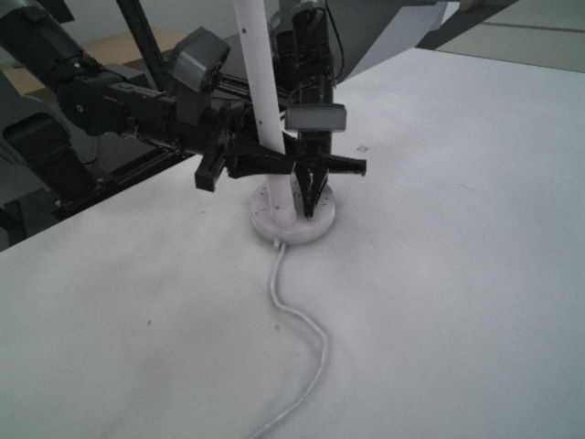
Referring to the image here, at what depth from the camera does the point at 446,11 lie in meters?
1.48

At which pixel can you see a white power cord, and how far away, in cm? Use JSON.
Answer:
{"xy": [322, 368], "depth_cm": 24.8}

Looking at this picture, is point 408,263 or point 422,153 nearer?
point 408,263

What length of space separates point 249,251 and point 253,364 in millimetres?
157

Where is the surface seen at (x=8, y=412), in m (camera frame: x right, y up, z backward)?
(-0.315, -0.214, -0.280)

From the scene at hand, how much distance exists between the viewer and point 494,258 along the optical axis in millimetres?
350

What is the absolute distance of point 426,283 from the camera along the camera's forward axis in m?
0.34

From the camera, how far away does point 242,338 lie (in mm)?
309

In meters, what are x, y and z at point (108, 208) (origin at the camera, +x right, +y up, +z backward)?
(-0.359, 0.021, -0.493)

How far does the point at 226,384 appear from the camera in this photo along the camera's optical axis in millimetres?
279

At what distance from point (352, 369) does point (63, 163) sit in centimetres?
57.1

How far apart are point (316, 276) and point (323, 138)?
0.20 meters

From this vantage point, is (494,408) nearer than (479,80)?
Yes

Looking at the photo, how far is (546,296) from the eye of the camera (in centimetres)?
31.0

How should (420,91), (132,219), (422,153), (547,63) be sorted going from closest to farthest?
(132,219), (422,153), (420,91), (547,63)

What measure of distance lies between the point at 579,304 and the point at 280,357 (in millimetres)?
362

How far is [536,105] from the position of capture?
0.60 m

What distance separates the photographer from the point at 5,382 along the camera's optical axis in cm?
30.1
